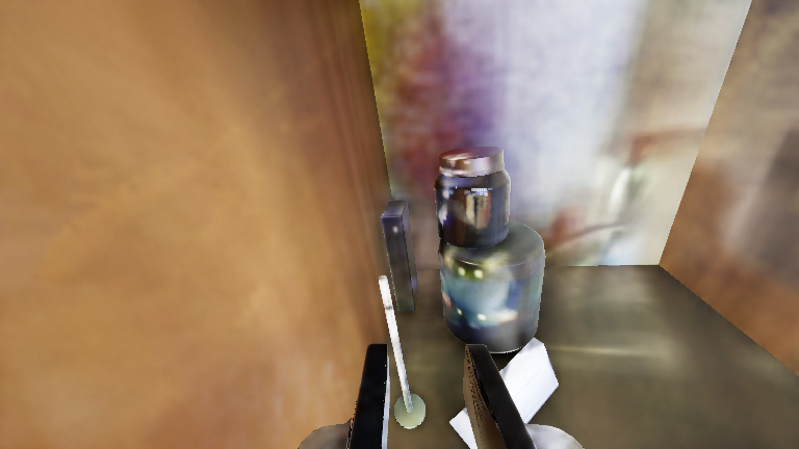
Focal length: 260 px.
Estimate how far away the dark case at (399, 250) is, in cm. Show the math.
True size ≈ 12.9 cm
Edges: (393, 201), (407, 310)
Apparent size = √((407 - 393)² + (310 - 201)²) = 110 px
Distance from the camera = focal length × true size / apparent size = 260 × 12.9 / 110 = 30.5 cm
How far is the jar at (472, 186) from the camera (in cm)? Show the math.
True size ≈ 8.9 cm
Edges: (472, 146), (472, 249)
Apparent size = 249 - 146 = 103 px
Distance from the camera = focal length × true size / apparent size = 260 × 8.9 / 103 = 22.5 cm
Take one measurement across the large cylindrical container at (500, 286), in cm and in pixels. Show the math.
True size ≈ 8.9 cm
Edges: (442, 292), (543, 283)
Apparent size = √((543 - 442)² + (292 - 283)²) = 101 px
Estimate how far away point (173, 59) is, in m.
0.078
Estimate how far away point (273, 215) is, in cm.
11.7
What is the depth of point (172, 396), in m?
0.073
